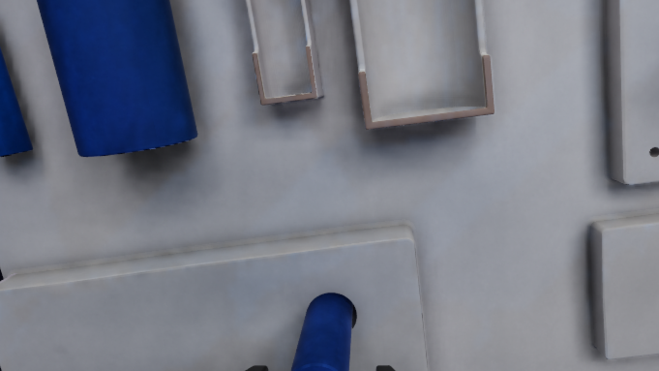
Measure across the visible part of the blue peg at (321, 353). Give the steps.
Actual size ≈ 1.5 cm
Endpoints: (297, 347), (349, 360)
Size in the image = √((349 − 297)² + (360 − 347)²) = 54 px
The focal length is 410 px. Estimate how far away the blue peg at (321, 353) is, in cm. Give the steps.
Depth = focal length × actual size / size in the image = 410 × 1.5 / 54 = 11.4 cm
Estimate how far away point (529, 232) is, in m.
0.149
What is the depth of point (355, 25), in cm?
12.0
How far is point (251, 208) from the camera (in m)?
0.148
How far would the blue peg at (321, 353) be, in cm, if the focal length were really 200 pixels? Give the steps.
Depth = focal length × actual size / size in the image = 200 × 1.5 / 54 = 5.6 cm
